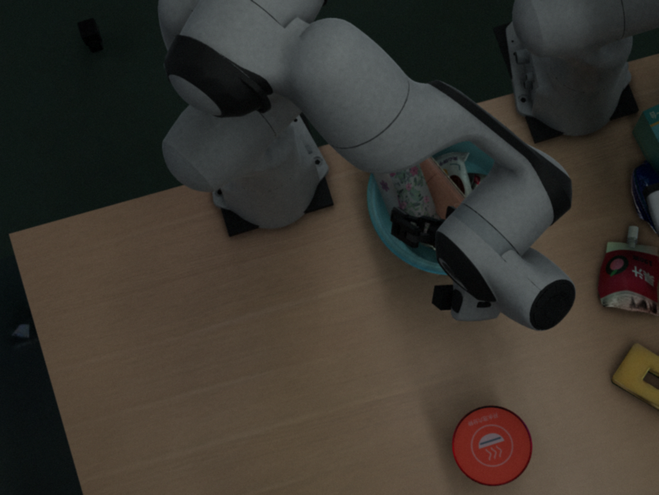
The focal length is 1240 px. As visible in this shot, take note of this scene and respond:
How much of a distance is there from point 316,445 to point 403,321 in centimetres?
22.8

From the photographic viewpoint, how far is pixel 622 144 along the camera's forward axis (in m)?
1.936

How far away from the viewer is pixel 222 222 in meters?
1.941

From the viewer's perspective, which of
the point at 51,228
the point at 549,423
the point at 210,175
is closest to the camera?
the point at 210,175

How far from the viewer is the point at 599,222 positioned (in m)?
1.907

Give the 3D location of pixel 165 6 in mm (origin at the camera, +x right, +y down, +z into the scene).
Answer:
(-178, -263, 1348)

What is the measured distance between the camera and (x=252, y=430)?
1.856 m

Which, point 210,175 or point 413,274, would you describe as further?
point 413,274

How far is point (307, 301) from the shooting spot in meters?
1.901

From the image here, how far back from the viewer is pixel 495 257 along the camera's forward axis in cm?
143.8

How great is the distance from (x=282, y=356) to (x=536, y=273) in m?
0.552

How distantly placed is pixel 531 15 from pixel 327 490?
74.6 centimetres

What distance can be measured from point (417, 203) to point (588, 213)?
0.911 ft

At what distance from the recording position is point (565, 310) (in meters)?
1.477

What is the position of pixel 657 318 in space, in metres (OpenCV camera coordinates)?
(0.494, 0.106, 1.865)

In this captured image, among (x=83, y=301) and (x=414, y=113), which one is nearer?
(x=414, y=113)

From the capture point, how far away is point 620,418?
183.0 cm

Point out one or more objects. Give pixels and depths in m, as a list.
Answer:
- red pouch (623, 279): 1.854 m
- yellow sponge block (632, 375): 1.818 m
